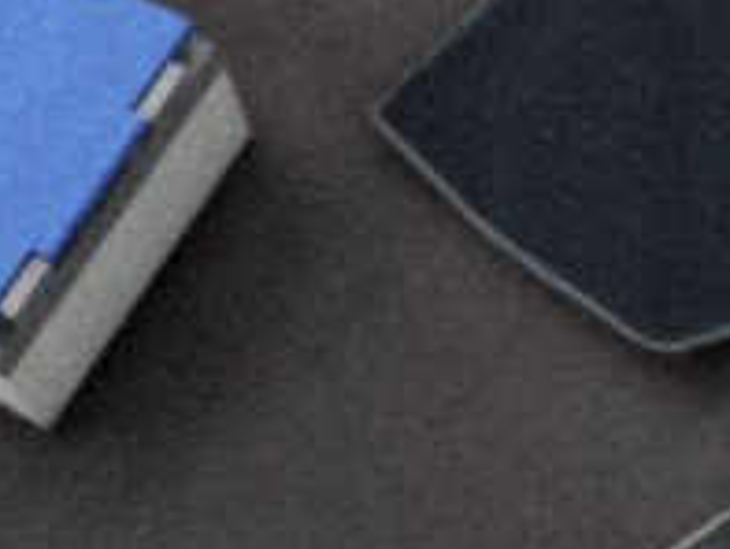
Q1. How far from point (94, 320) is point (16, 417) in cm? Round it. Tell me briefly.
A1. Point (94, 320) lies at a distance from point (16, 417) of about 6cm.

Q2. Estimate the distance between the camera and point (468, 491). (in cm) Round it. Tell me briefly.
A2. Along the camera's viewing axis, point (468, 491) is 110cm out.

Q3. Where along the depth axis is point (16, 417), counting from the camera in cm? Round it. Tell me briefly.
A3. The estimated depth of point (16, 417) from the camera is 115cm.

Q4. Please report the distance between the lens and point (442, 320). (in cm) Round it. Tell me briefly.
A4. The image puts point (442, 320) at a depth of 114cm.

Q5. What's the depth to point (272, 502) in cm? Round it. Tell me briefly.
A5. Point (272, 502) has a depth from the camera of 112cm.

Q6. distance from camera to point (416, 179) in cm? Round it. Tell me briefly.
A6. Looking through the camera, point (416, 179) is about 117cm away.

